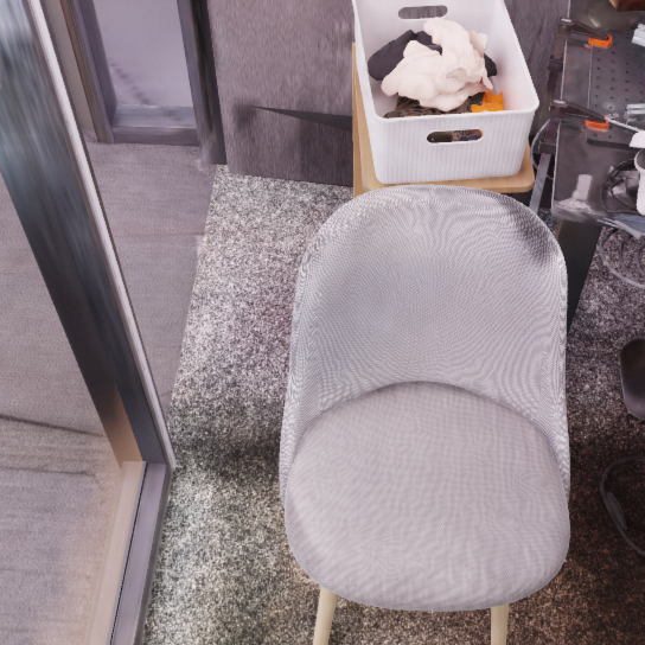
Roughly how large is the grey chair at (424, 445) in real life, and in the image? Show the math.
Real span: about 65.7 cm
Endpoints: (424, 184), (424, 610)
Span in pixels = 610 - 184 = 426 px
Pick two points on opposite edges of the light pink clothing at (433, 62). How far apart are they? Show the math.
Real span: about 16.3 cm
Endpoints: (404, 53), (488, 79)
Span in pixels = sqrt((488 - 404)^2 + (79 - 53)^2) = 88 px
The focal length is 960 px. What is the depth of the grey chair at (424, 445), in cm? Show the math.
Depth = focal length * real span / span in pixels = 960 * 65.7 / 426 = 148.1 cm
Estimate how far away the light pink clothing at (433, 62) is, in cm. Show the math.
Depth = focal length * real span / span in pixels = 960 * 16.3 / 88 = 177.8 cm
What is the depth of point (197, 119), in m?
2.601
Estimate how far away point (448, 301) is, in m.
1.602
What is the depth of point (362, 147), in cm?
181.7
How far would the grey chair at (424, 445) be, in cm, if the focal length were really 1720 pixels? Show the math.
Depth = focal length * real span / span in pixels = 1720 * 65.7 / 426 = 265.3 cm
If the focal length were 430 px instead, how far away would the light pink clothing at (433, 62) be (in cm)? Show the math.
Depth = focal length * real span / span in pixels = 430 * 16.3 / 88 = 79.6 cm
